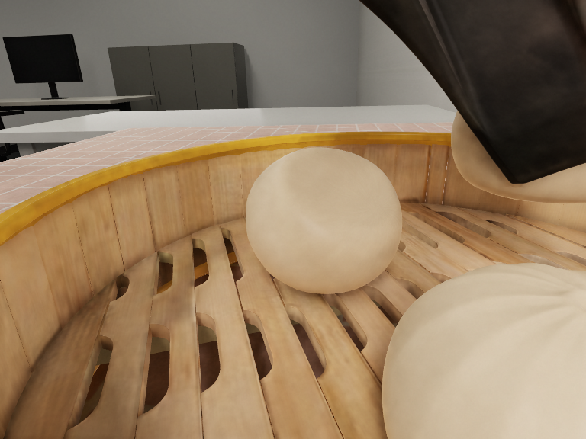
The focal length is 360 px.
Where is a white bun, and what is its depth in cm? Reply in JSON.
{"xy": [328, 221], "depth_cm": 10.1}
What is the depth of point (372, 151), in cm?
20.1
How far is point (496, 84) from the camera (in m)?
0.084
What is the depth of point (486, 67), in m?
0.084
